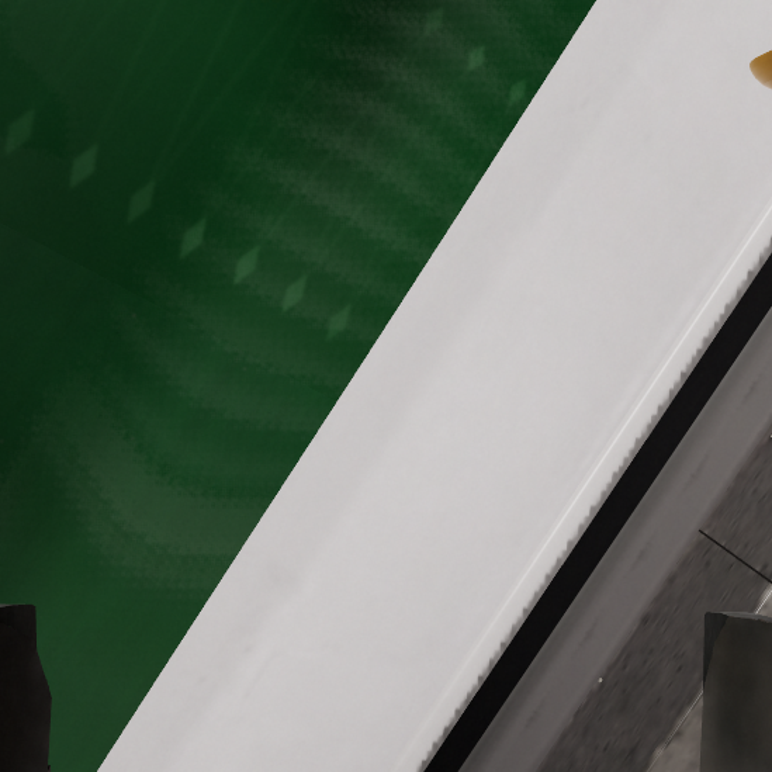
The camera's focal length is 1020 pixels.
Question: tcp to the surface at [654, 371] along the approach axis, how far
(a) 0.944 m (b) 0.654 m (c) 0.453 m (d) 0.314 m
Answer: d

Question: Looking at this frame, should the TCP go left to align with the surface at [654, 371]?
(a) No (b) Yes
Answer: a

